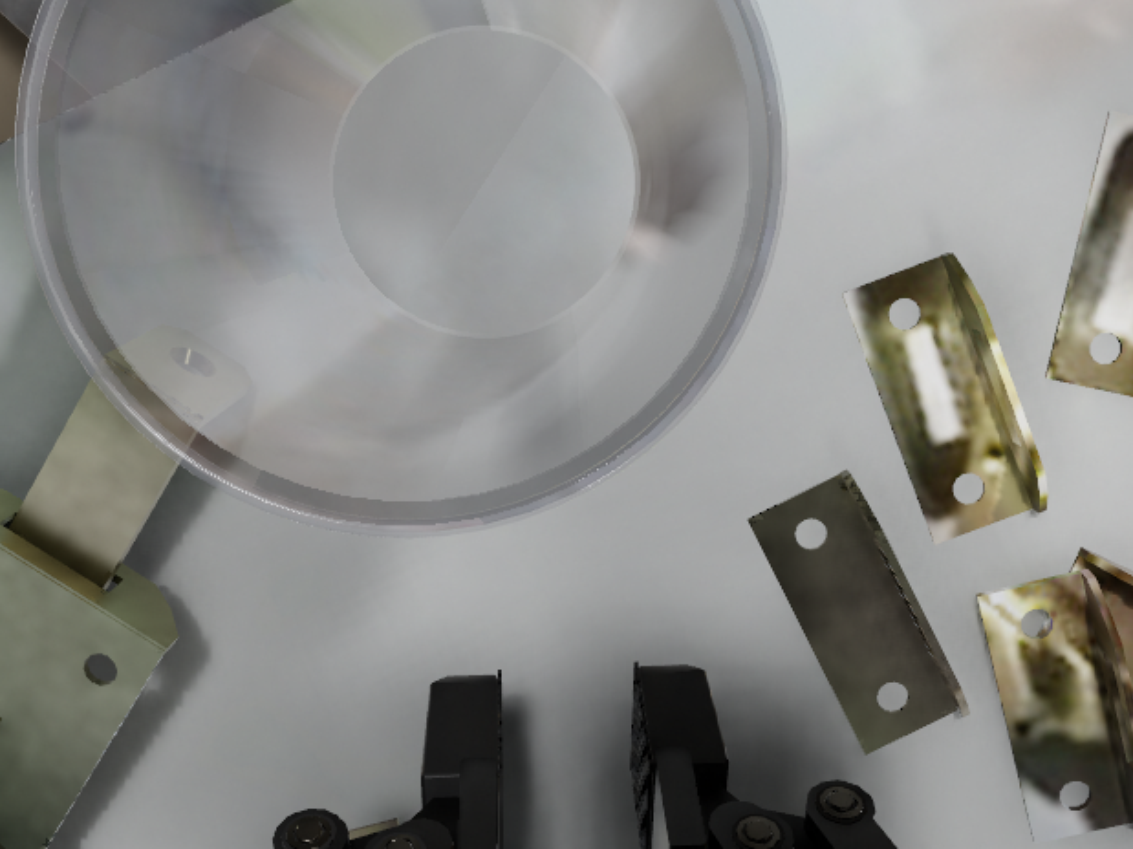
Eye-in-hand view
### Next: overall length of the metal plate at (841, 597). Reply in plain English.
Approximately 40 mm.

